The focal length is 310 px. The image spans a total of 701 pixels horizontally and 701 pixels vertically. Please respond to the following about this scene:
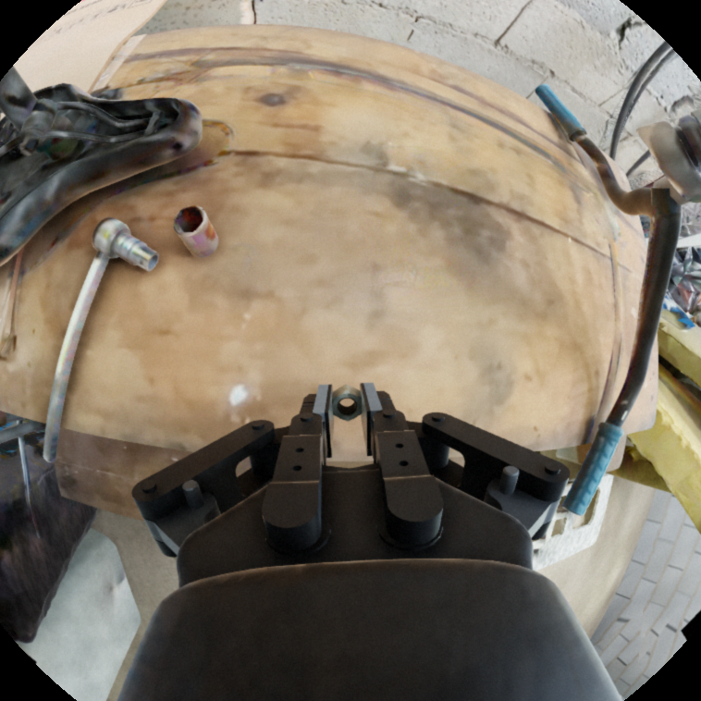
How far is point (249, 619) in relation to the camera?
0.064 feet

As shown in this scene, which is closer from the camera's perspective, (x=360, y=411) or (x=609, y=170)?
(x=360, y=411)

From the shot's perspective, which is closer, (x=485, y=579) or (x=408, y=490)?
(x=485, y=579)

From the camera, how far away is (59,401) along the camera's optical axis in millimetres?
147

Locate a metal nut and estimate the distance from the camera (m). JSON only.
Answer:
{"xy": [347, 416], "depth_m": 0.151}

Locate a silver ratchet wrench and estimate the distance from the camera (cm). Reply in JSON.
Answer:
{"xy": [114, 242], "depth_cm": 15.2}

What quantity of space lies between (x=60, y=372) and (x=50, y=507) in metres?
0.746

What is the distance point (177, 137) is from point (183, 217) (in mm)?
60

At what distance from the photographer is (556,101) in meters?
0.265

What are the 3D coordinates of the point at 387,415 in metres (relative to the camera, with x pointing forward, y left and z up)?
(0.112, -0.014, -0.024)

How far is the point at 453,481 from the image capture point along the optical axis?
101 mm

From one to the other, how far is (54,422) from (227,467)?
187 millimetres

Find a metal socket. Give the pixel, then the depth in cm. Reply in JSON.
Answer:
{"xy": [189, 227], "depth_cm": 16.7}

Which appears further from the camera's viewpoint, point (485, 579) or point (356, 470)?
point (356, 470)

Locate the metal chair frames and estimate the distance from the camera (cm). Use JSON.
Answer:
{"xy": [36, 425], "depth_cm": 39.5}

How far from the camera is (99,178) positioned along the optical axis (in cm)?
13.9

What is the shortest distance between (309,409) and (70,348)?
179 mm

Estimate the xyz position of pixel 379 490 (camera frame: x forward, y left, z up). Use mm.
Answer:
(74, -8, -37)

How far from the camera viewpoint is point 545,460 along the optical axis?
0.076m

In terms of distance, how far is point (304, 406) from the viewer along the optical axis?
139 millimetres

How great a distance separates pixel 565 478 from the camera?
66 millimetres
